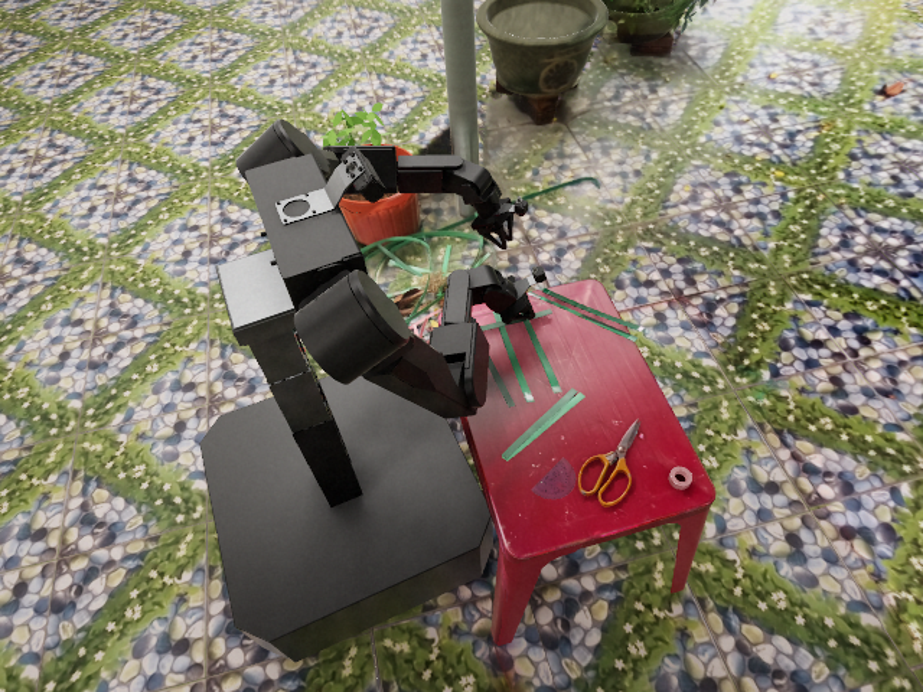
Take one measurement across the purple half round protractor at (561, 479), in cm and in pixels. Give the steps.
Real span ~ 8.6 cm
Opposite edges: (543, 497), (573, 468)
Apparent span = sqrt((573 - 543)**2 + (497 - 468)**2) = 42 px
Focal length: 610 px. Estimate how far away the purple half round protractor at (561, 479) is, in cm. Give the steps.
Depth = focal length * real span / apparent span = 610 * 8.6 / 42 = 124.9 cm
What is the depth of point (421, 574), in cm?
135.6
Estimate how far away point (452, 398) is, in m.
1.046
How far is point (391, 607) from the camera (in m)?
1.437
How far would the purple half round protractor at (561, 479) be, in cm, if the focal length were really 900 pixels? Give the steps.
Depth = focal length * real span / apparent span = 900 * 8.6 / 42 = 184.3 cm
